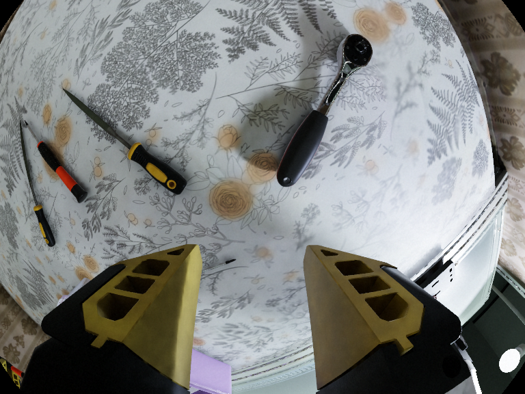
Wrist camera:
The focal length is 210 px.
Question: With a tolerance of 3 centimetres, is the gripper pointed at the yellow black file @ (166, 178)? True or false?
Answer: false

Question: How far must you still advance to be level with the long yellow black file @ (44, 227)? (in cm)
Answer: 6.9

Question: How far is the orange black screwdriver @ (59, 169) displaced sideways from the gripper fingers? (in cm) Count right as positive.
Answer: -21.1

Question: The long yellow black file @ (44, 227), left or right of the fingertips, and how much? (in cm) Use signs: + is right.
Answer: -28.4

Question: Figure out the distance from the fingertips to the spot at (74, 178). (in cm)
Answer: 22.1

Question: How far in front of the tool tip does the yellow black file @ (166, 178) sit along the tool axis, ignoring sideways offset? (in cm)
Answer: 8.3

Question: What's the hand-relative offset to the spot at (475, 92)? (in cm) Use signs: + is right and up and forward.
Answer: [+28.8, +11.0, +13.0]

